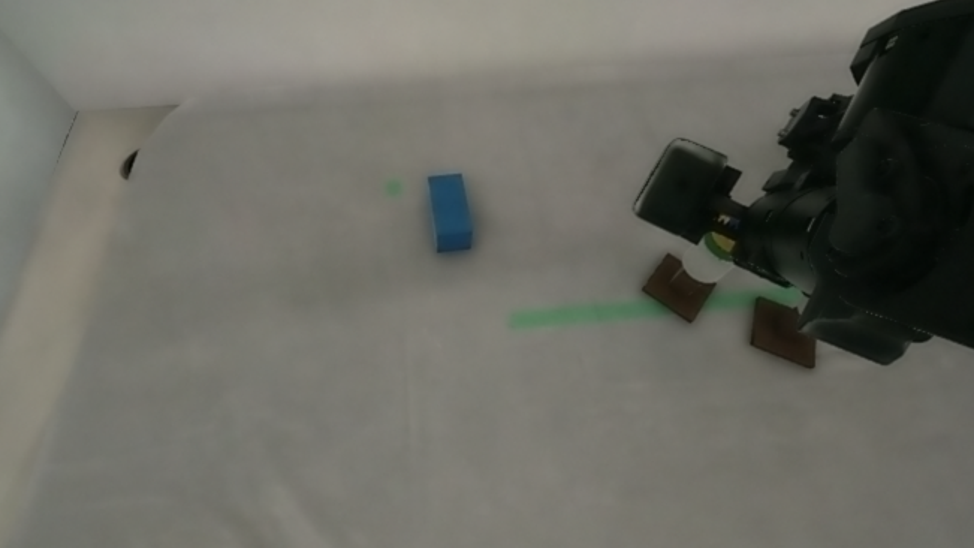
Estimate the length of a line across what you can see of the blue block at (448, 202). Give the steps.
Physical size ~ 8.9 cm
Edges: (445, 175), (455, 251)
Size in pixels = sqrt((455 - 445)**2 + (251 - 175)**2) = 77 px
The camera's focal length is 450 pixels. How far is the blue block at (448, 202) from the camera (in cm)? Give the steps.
Depth = focal length * physical size / size in pixels = 450 * 8.9 / 77 = 52.0 cm
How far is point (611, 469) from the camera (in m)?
0.404
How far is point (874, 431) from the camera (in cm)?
42.7
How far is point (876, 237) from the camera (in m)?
0.140
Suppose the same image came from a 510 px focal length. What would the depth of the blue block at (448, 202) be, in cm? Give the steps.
Depth = focal length * physical size / size in pixels = 510 * 8.9 / 77 = 58.9 cm
